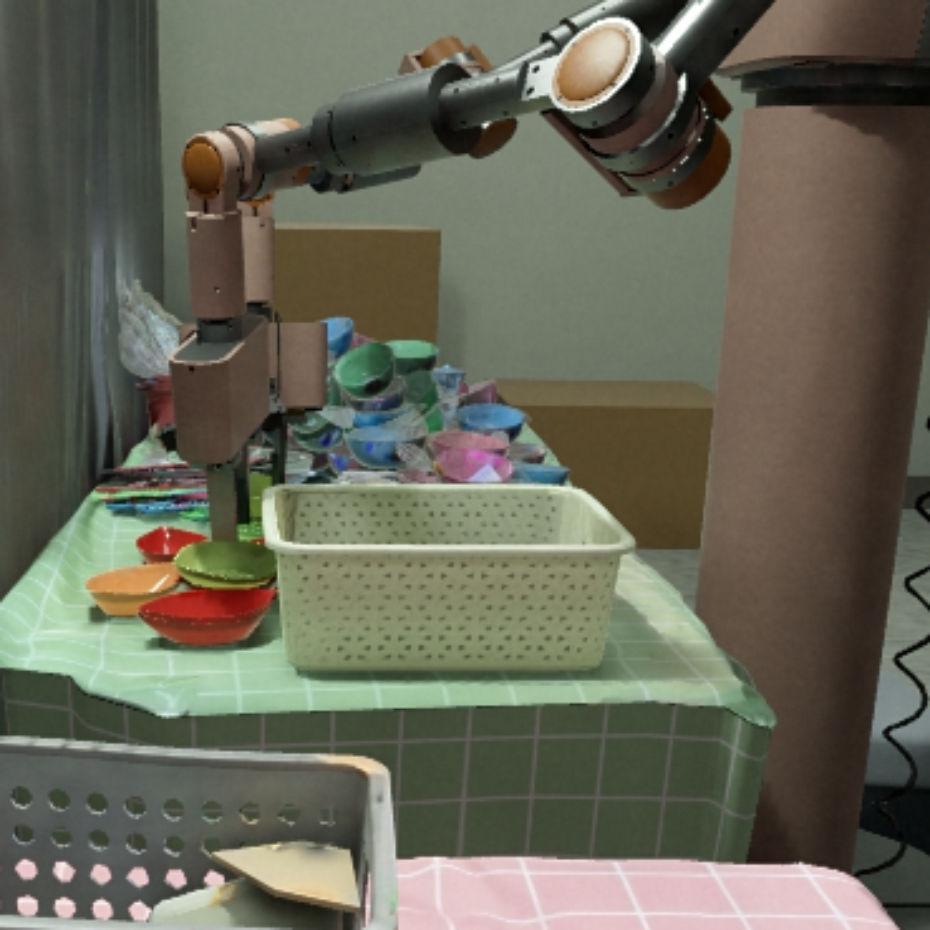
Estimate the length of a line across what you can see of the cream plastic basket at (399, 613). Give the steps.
Actual size ≈ 25.1 cm
Edges: (277, 577), (617, 577)
Apparent size = 617 - 277 = 340 px
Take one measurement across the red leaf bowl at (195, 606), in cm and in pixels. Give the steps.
Actual size ≈ 9.7 cm
Edges: (146, 604), (266, 604)
Apparent size = 266 - 146 = 120 px
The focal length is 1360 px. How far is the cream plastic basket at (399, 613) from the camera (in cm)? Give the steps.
Depth = focal length * actual size / apparent size = 1360 * 25.1 / 340 = 100.4 cm
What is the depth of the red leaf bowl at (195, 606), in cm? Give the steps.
Depth = focal length * actual size / apparent size = 1360 * 9.7 / 120 = 109.9 cm
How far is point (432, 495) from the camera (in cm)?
116.7
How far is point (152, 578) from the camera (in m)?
1.194
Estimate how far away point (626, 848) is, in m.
1.022
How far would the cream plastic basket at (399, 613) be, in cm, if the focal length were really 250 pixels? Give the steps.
Depth = focal length * actual size / apparent size = 250 * 25.1 / 340 = 18.5 cm
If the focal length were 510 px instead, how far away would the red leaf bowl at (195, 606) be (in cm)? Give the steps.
Depth = focal length * actual size / apparent size = 510 * 9.7 / 120 = 41.2 cm
